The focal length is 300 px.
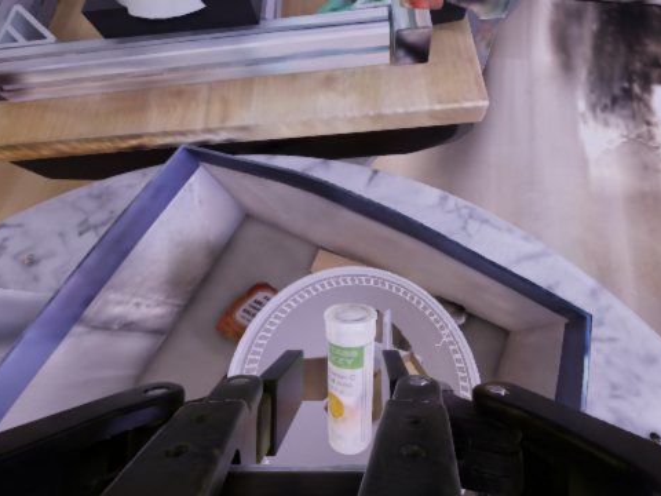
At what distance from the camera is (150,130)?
354 mm

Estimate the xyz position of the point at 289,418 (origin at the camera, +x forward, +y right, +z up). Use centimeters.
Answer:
(10.3, -1.3, -5.8)

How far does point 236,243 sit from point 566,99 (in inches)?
60.37

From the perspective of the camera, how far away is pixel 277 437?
0.294ft

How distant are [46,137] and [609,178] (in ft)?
5.05

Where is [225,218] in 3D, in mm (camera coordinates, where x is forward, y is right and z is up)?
(322, -106, 31)

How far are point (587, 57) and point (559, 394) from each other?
1771 mm

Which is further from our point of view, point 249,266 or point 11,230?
point 11,230

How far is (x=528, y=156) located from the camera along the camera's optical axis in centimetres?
110.5

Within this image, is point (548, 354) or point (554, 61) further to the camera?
point (554, 61)

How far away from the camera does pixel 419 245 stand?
8.30 inches

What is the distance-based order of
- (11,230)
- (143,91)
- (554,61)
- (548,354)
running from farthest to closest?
(554,61), (11,230), (143,91), (548,354)

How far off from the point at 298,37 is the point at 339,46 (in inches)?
1.68

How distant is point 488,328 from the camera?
0.853ft

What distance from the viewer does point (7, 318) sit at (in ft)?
0.87

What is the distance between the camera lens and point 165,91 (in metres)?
0.37

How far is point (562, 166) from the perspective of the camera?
1.06 meters
